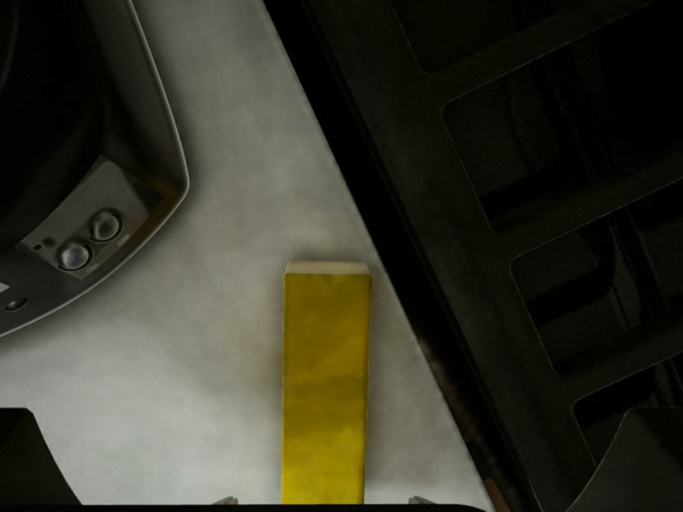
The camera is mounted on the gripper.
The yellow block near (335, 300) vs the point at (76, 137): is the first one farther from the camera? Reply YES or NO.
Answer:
YES
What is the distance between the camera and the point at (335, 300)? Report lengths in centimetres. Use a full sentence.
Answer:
The distance between the lens and the point at (335, 300) is 18.1 centimetres.
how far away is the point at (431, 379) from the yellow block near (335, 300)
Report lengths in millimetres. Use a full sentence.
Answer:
The estimated distance from the point at (431, 379) to the yellow block near (335, 300) is 58 millimetres.
